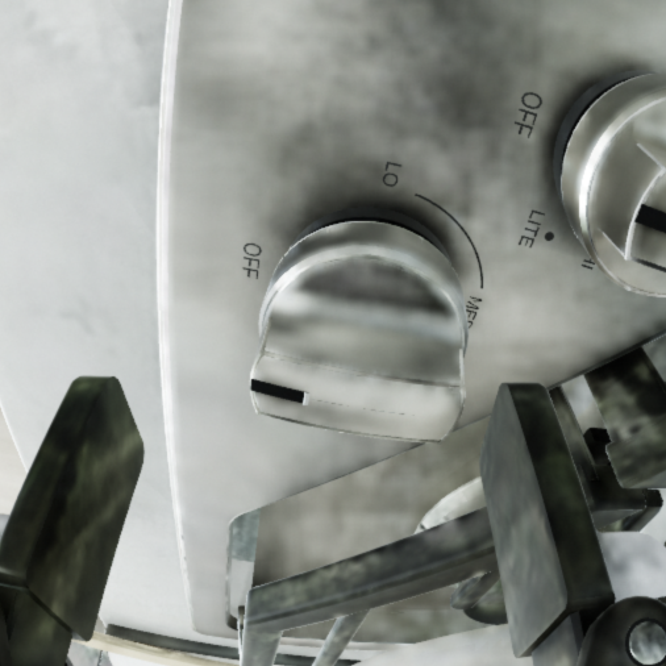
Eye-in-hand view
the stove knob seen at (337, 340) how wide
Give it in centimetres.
I'd say 3.9 centimeters.

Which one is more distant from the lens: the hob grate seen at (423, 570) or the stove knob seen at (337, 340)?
The hob grate is more distant.

